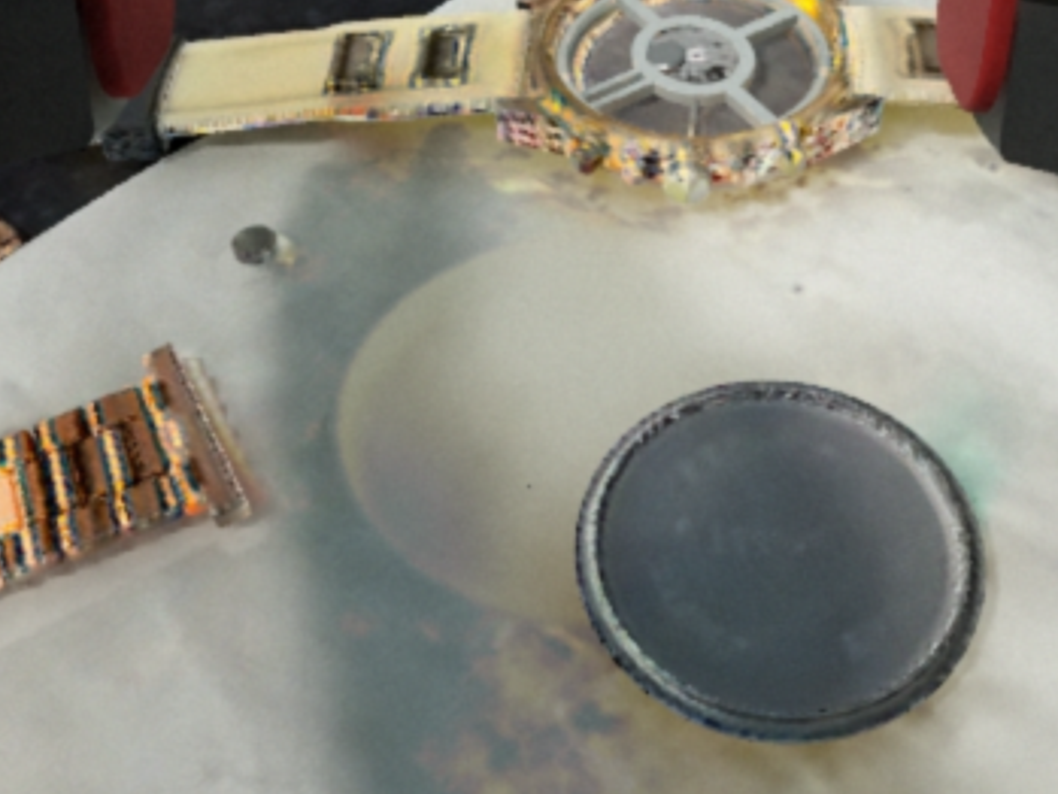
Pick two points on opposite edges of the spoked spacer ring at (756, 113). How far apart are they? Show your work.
Real size ≈ 4.3 cm
Opposite edges: (564, 37), (830, 59)
Size in pixels = √((830 - 564)² + (59 - 37)²) = 267 px
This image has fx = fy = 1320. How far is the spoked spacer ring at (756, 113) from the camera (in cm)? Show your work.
Depth = focal length · real size / size in pixels = 1320 · 4.3 / 267 = 21.3 cm
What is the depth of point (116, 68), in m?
0.135
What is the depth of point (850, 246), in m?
0.195
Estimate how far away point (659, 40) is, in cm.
21.5
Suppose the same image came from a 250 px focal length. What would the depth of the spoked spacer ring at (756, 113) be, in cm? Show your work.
Depth = focal length · real size / size in pixels = 250 · 4.3 / 267 = 4.0 cm
